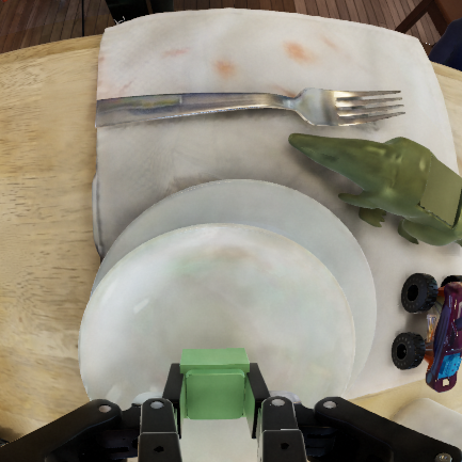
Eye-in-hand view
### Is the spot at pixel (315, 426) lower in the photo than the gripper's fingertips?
Yes.

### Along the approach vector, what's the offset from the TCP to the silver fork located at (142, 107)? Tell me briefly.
Looks like 1.3 inches.

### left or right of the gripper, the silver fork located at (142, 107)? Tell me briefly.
Left!

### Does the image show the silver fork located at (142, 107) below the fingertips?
No.

